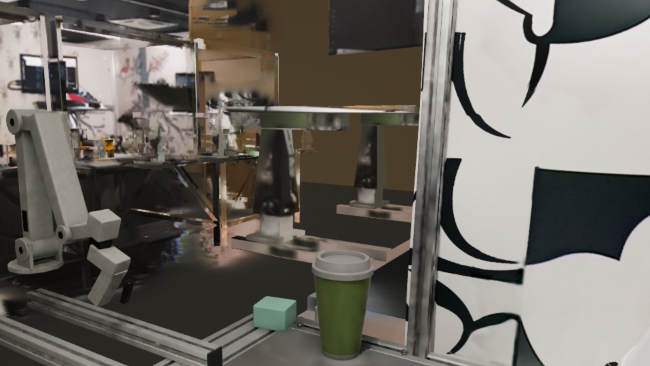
Teleop here, how wide is the mint green box so I can set the jaws? [centimetres] Roughly is fine. Say it as you would aloud.
=> eight centimetres
The green cup: how wide? [centimetres] Roughly is fine. Say it as you would aloud.
=> seven centimetres
At what distance from the camera does the mint green box appear? [centimetres] Roughly is fine. Say it as you would aloud.
=> eighty-six centimetres
In the real world, how long is the green cup? [centimetres] Roughly is fine. Say it as you would aloud.
=> sixteen centimetres
